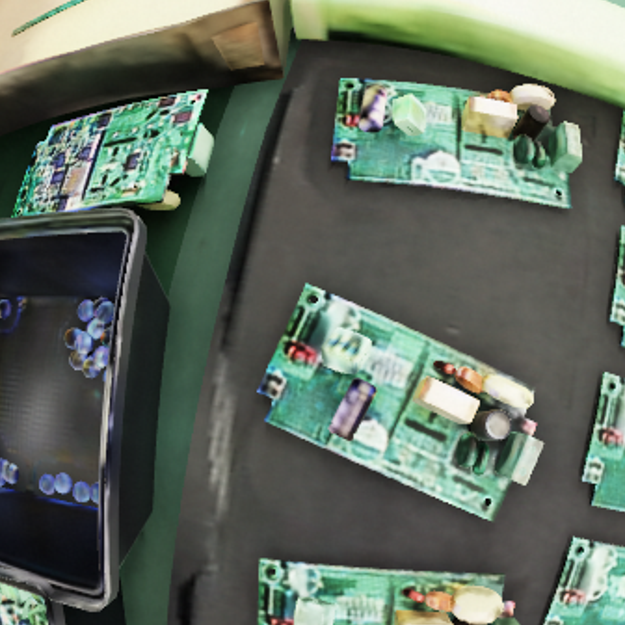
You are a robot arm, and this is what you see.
Going by depth from the camera, is the yellow green bar at pixel (482, 10) the nearer one relative to the surface at (173, 6)? Return a boolean. -> true
Going by depth from the camera, is the surface at (363, 110) the nearer one relative to the surface at (337, 603)? Return a boolean. -> false
Going by depth from the camera, is the surface at (332, 25) the nearer one relative to the surface at (190, 605)? Return a boolean. -> false
Roughly how far is the surface at (332, 25) from the yellow green bar at pixel (482, 10) in the actual scene (meters)? Reply in plain English. -> Straight line: 0.058 metres.
Tell me: the surface at (205, 257) or the surface at (371, 482), which is nearer the camera? Reply in plain English. -> the surface at (371, 482)
